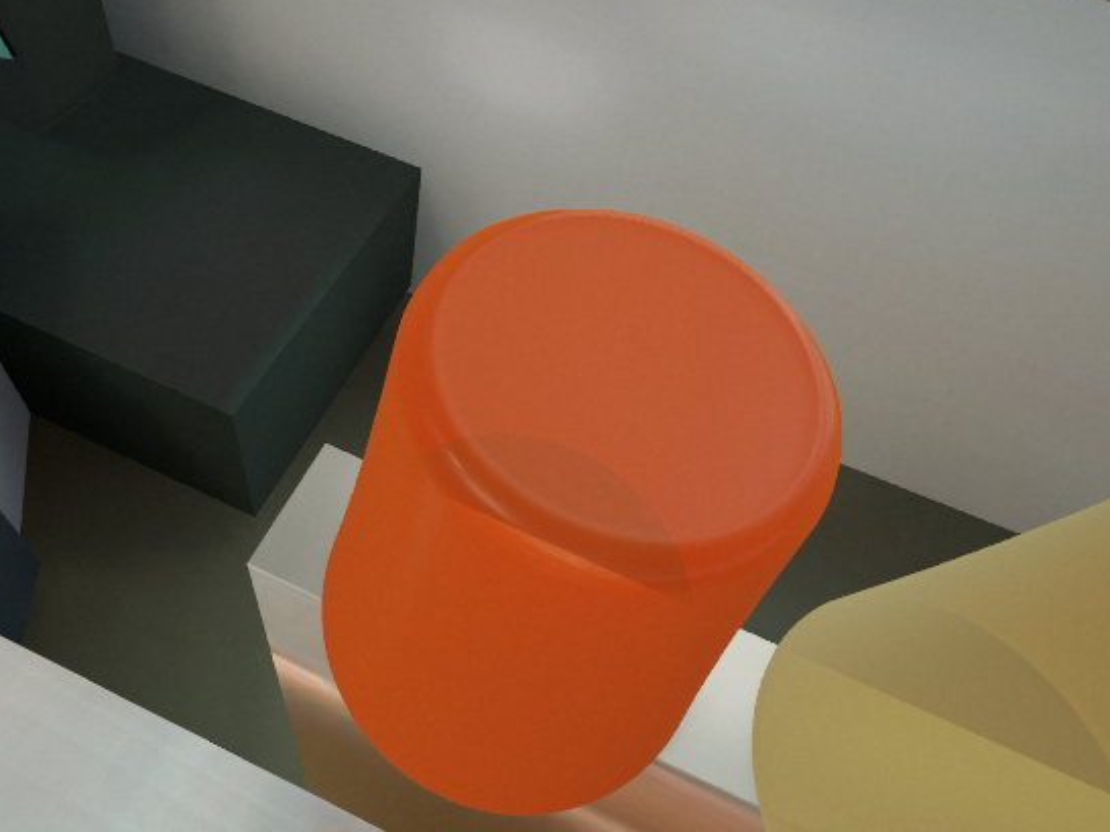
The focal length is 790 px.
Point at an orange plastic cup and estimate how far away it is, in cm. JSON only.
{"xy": [503, 491], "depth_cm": 8.2}
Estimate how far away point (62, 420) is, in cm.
100.3
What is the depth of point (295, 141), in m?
1.07
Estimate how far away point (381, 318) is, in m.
1.17
